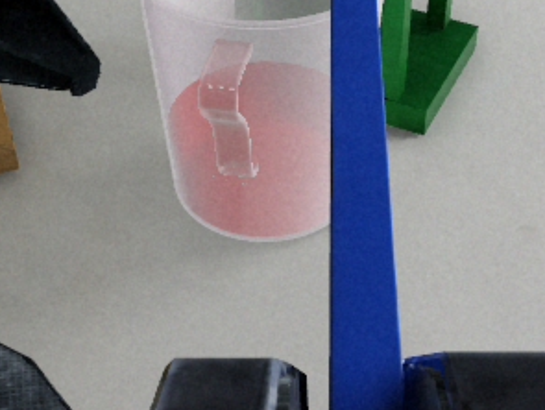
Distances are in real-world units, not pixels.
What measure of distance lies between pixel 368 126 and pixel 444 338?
252mm

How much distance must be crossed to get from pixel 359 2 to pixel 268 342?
235 millimetres

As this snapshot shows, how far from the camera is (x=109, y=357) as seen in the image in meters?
0.34

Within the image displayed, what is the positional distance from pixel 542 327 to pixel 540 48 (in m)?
0.15

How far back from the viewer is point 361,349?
0.07 metres

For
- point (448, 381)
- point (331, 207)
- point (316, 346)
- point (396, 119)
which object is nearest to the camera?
point (448, 381)

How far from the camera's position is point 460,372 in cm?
6.1

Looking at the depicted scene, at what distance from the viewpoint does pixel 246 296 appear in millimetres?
353

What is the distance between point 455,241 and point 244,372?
312 mm

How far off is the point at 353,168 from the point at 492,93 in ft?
1.14

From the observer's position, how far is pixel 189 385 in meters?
0.06

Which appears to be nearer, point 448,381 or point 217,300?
point 448,381

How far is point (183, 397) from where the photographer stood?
0.198 feet

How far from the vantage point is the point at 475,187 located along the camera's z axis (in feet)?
1.27

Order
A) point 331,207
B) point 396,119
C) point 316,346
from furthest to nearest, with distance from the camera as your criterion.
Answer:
point 396,119 > point 316,346 > point 331,207

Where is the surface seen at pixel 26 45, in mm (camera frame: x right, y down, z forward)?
(-34, -22, 153)

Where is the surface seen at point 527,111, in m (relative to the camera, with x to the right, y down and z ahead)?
(0.100, -0.036, 0.419)

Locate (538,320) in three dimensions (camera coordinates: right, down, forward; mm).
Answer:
(85, 37, 343)

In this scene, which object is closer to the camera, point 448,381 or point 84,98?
point 448,381

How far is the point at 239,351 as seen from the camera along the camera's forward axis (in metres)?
0.34

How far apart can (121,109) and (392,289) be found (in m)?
0.35

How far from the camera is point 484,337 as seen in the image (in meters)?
0.34
